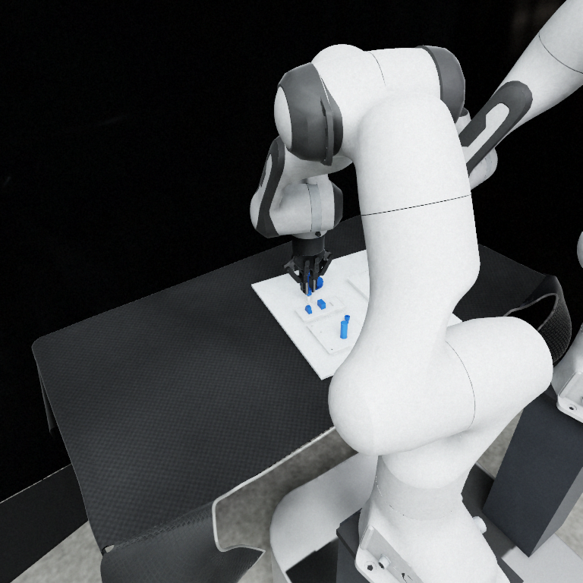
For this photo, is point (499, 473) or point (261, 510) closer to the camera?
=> point (499, 473)
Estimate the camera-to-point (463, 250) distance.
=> 43.6 centimetres
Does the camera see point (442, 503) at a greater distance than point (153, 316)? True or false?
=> false
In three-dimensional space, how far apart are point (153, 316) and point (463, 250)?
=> 88.8 centimetres
